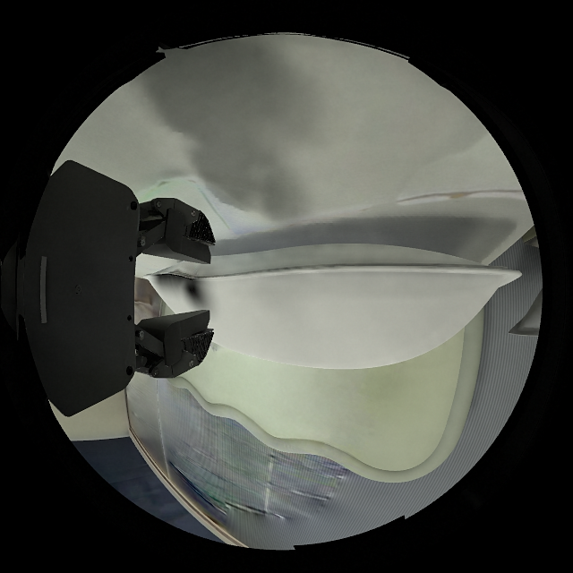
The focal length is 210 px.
Which lies nearer to the arm's fingertips, the point at [285, 347] or the point at [242, 314]? Reply in plain English. The point at [242, 314] is the closer one.
Quick one: in the hand's frame, is the white pillow at [267, 316] up or down from the tool line, and how far? Reply in plain English. It's 1.4 inches down.
In the end effector's frame, what is the left/right and up/down move toward the point at [305, 312]? Reply in plain English. 3.8 inches to the right and 1.0 inches down to line up with the point at [305, 312].
State whether the white pillow at [267, 316] appears left or right of the gripper. Reply in plain English. Right for the white pillow at [267, 316].
